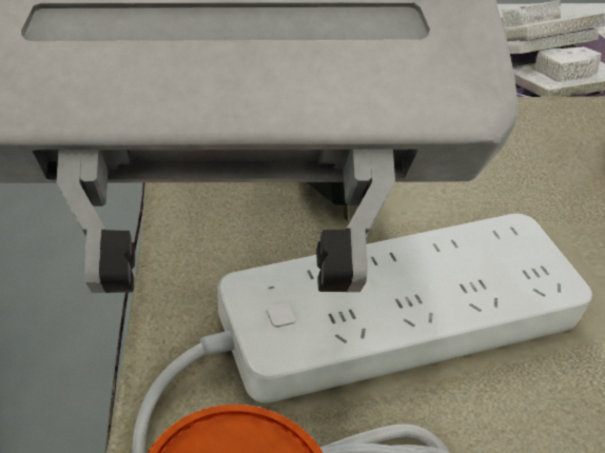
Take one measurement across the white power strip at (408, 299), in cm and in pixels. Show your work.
True size ≈ 23.4 cm
Edges: (203, 349), (567, 261)
Size in the image = sqrt((567 - 203)^2 + (349 - 261)^2) = 374 px
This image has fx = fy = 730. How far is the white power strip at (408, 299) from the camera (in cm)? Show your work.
Distance = focal length * true size / size in the image = 730 * 23.4 / 374 = 45.7 cm
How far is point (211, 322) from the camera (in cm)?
46.2
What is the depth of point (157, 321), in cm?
46.3
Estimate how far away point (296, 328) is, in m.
0.423
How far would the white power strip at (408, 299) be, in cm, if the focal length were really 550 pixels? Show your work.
Distance = focal length * true size / size in the image = 550 * 23.4 / 374 = 34.4 cm
